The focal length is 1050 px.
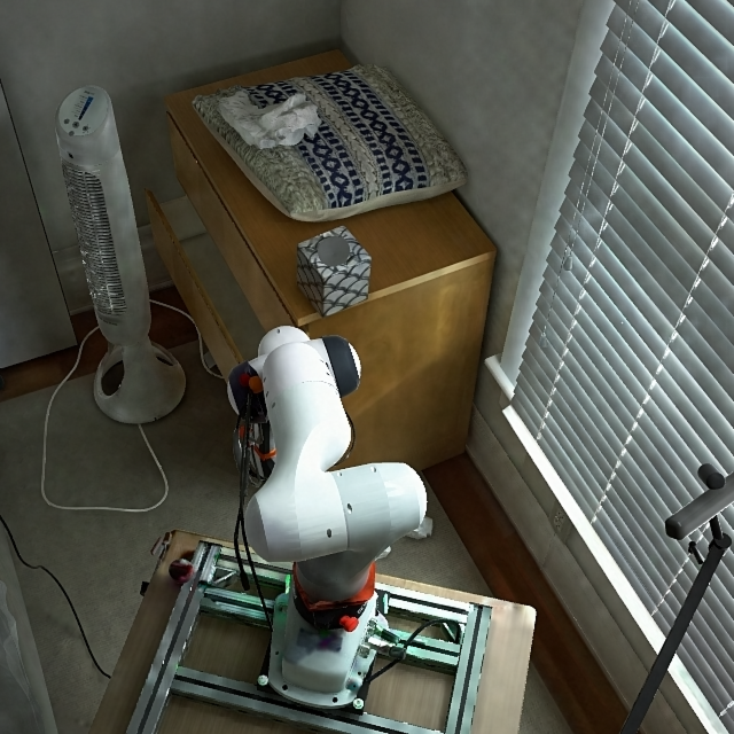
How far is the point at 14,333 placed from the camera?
2924 mm

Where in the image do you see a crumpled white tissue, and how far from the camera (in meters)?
(260, 122), 2.243 meters

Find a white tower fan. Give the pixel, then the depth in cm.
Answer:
(93, 123), 220.1 cm

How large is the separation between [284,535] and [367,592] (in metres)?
0.237

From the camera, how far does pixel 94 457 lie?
9.287 ft

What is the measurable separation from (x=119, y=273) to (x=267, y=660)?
3.869 feet

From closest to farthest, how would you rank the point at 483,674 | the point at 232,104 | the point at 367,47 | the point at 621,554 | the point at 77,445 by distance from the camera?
the point at 483,674
the point at 621,554
the point at 232,104
the point at 367,47
the point at 77,445

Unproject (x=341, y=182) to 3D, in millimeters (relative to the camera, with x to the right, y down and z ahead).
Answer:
(-56, -399, 2274)

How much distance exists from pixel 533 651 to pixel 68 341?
1.558 m

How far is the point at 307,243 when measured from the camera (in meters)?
2.125

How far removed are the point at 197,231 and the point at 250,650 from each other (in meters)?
1.479

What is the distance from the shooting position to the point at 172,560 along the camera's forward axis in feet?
5.959

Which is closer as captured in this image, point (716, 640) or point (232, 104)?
point (716, 640)

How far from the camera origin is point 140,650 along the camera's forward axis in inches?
67.43

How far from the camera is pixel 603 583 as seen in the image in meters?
2.400

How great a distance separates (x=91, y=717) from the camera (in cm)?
240.3

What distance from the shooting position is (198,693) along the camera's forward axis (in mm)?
1640

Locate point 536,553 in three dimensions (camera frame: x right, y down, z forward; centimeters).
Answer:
(43.5, 47.9, 269.8)

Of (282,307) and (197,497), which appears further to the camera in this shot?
(197,497)
